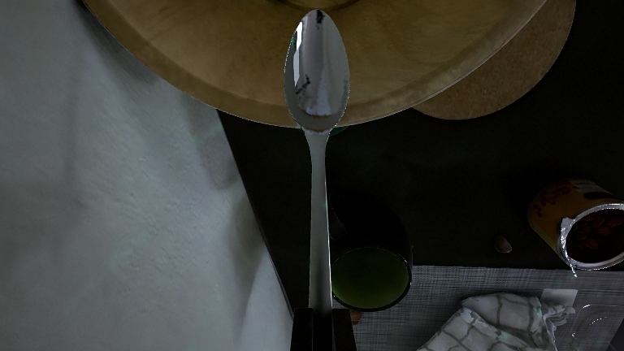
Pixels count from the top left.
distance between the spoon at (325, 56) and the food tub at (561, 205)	34.2 cm
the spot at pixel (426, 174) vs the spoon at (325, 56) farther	The spot at pixel (426, 174)
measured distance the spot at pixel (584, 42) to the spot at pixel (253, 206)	40.5 cm
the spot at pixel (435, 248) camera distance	42.8 cm
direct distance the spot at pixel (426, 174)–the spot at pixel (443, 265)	14.4 cm
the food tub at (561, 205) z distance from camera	34.6 cm
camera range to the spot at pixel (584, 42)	31.3 cm
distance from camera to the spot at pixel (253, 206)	42.4 cm
